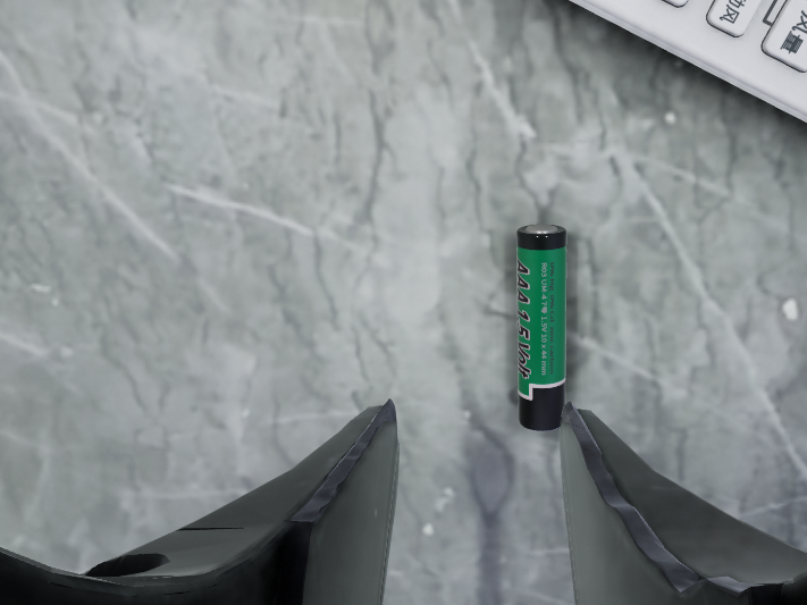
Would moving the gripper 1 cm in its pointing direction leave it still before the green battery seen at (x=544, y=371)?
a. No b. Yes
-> b
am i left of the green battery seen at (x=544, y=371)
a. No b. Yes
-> b
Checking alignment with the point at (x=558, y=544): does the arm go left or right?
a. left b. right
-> b
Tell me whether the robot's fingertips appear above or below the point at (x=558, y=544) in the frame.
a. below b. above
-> b
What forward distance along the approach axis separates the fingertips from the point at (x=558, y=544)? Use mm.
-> 5 mm.
